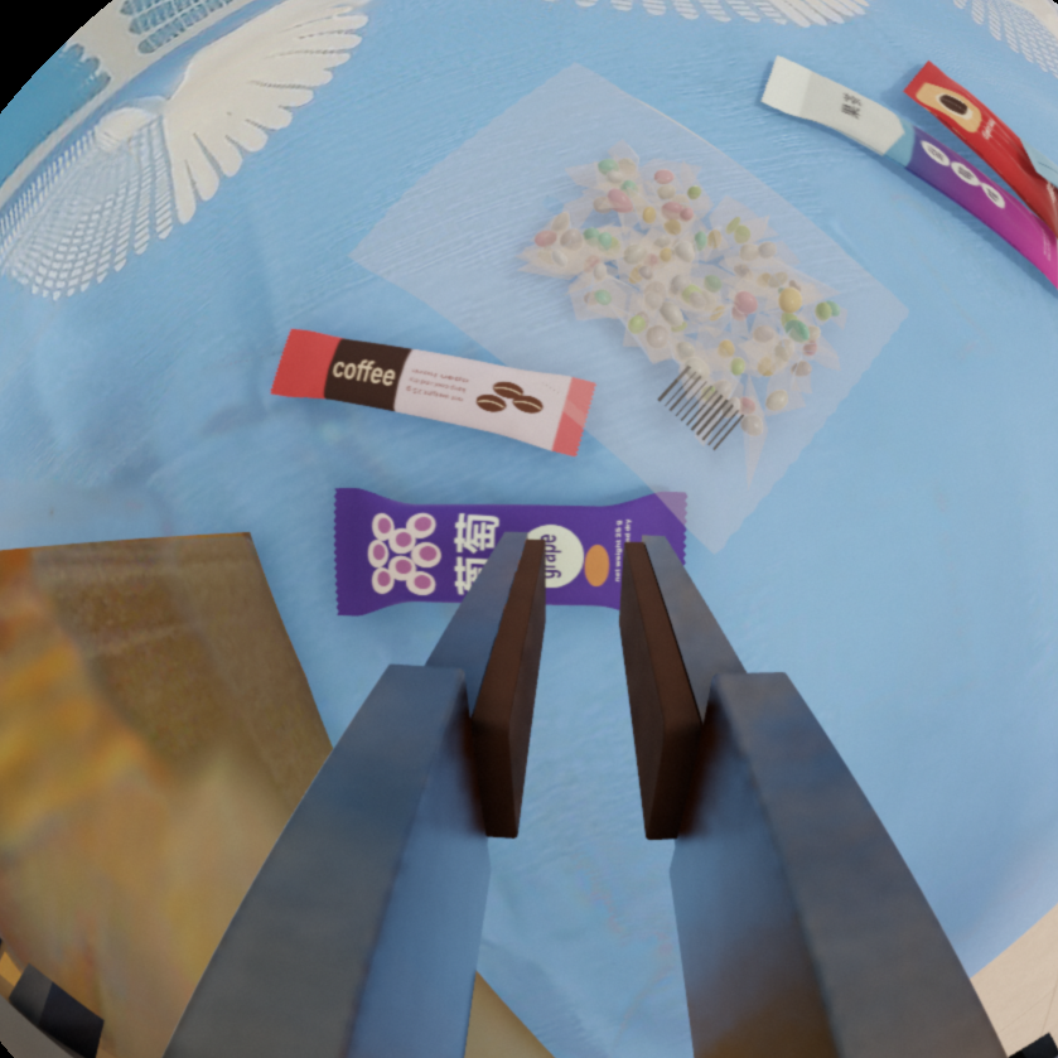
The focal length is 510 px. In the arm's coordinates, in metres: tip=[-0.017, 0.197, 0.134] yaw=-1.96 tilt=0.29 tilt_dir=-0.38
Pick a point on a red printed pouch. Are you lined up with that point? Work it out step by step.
Red printed pouch: pixel (1001, 175)
Spot straight below the gripper: (582, 559)
Offset right in the image ≈ 0.174 m
Offset up in the image ≈ 0.173 m
Image right, in the arm's axes = (cos(yaw), sin(yaw)) = (cos(-1.96), sin(-1.96)) = (-0.379, -0.925)
Image up, in the arm's axes = (-sin(yaw), cos(yaw)) = (0.925, -0.379)
Move = offset right × image right + offset up × image up = 0.174 × (-0.379, -0.925) + 0.173 × (0.925, -0.379) = (0.094, -0.227) m
Goal = tip + move = (-0.017, 0.197) + (0.094, -0.227) = (0.077, -0.030) m
Length of the move = √(0.094² + (-0.227)²) = 0.246 m
Lined up (within 0.02 m)? 0.246 ≥ 0.02, so no
